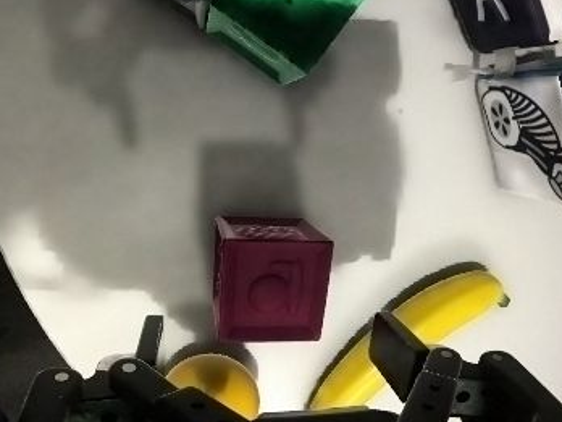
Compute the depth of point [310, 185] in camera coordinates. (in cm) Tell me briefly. Roughly 24.5 cm from the viewpoint.
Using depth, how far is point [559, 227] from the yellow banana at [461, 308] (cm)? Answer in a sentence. I get 14.4 cm.
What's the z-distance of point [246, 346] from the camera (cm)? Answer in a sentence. The camera is 25.7 cm from point [246, 346].
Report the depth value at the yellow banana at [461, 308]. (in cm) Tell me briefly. Somewhere near 24.5 cm.
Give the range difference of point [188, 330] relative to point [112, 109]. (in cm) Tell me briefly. 3.5 cm farther.
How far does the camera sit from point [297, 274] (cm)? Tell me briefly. Roughly 19.8 cm from the viewpoint.
